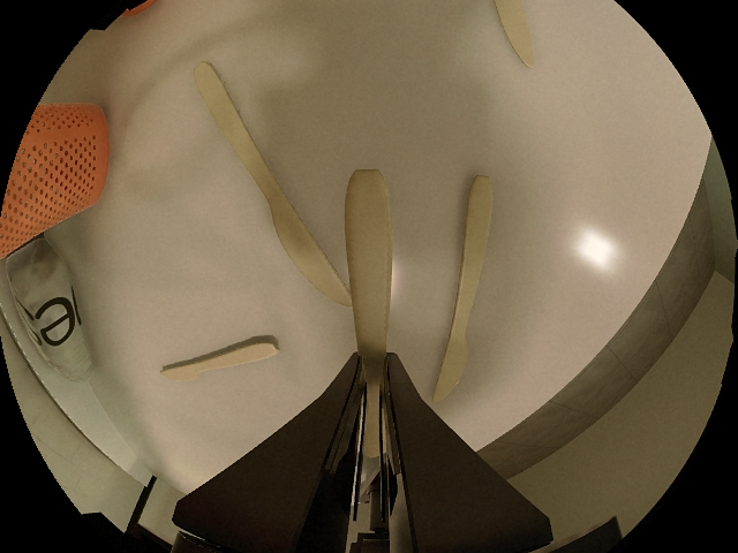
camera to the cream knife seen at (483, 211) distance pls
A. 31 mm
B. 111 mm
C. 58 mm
B.
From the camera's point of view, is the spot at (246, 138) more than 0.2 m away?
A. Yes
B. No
B.
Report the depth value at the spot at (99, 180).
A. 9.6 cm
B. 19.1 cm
A.
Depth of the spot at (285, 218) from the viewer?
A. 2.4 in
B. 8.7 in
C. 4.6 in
C.
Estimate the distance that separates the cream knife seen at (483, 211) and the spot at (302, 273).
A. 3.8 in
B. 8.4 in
A.
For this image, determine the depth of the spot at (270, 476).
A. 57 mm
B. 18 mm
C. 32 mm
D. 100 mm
C.
